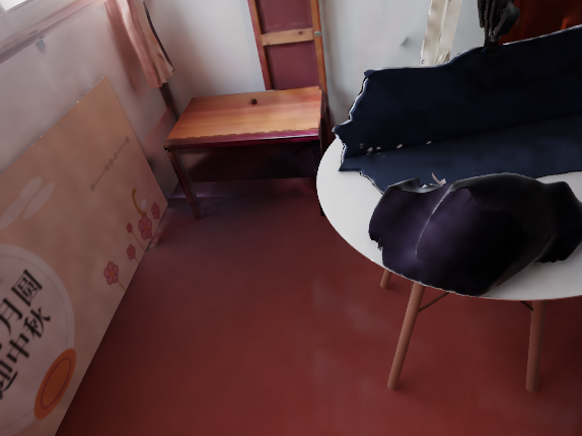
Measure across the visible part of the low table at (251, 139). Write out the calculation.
Real size ≈ 86.9 cm
Endpoints: (172, 166), (326, 114)
Size in the image = √((326 − 172)² + (166 − 114)²) = 163 px
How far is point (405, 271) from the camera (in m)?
0.741
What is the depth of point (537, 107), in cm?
102.1
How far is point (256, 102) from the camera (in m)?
2.039
